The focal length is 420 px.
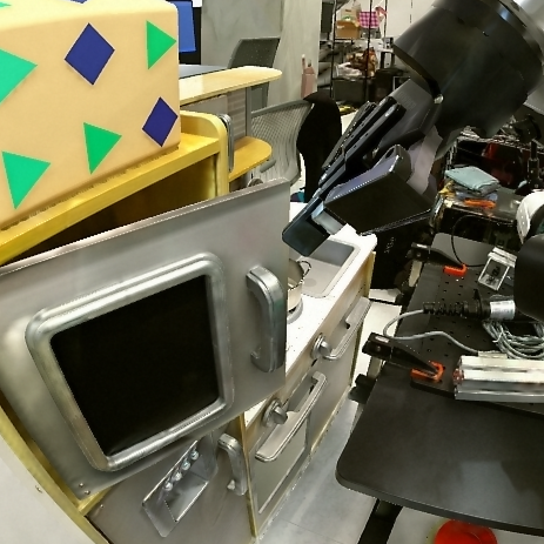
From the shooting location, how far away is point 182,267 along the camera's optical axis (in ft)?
0.912

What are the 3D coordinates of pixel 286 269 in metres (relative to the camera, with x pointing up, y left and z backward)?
(0.002, -0.012, -0.361)

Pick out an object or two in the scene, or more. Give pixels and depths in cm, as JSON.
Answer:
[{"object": "grey door", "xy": [200, 317], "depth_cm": 31.9}, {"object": "patterned block", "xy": [22, 119], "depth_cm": 20.0}]

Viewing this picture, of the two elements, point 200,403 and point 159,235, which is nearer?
point 159,235

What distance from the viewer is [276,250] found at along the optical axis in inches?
13.45

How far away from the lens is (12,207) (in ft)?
0.704

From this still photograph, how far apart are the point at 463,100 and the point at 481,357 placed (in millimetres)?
392

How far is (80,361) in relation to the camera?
10.35 inches

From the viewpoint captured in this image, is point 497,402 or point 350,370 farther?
point 350,370

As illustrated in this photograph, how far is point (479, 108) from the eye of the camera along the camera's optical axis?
0.553 ft

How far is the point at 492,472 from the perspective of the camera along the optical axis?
1.266ft

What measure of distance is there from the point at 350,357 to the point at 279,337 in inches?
37.24

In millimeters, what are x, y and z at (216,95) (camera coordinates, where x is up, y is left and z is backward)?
(313, 103, -700)

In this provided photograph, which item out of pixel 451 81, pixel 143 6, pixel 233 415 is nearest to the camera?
pixel 451 81

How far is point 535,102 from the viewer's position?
0.208 meters

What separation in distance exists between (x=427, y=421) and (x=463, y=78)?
0.409 m

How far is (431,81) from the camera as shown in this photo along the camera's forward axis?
177 mm

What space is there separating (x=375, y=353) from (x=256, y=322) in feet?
0.722
